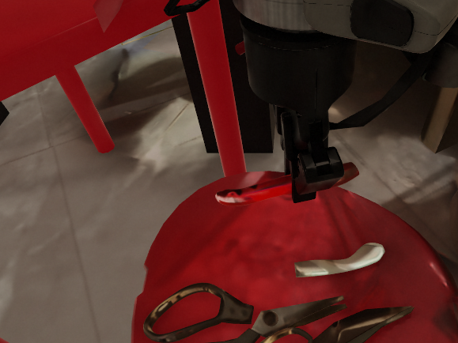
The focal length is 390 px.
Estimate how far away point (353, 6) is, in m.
0.187
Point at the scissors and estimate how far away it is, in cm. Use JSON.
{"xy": [283, 314], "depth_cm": 38.4}
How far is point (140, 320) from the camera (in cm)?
39.4
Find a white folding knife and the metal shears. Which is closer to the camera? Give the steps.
White folding knife: pixel (373, 254), depth ≈ 41.7 cm
Metal shears: pixel (345, 336), depth ≈ 36.2 cm
Compare the depths: 36.2 < 41.7
Closer to the camera: metal shears
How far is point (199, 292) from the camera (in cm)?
41.4
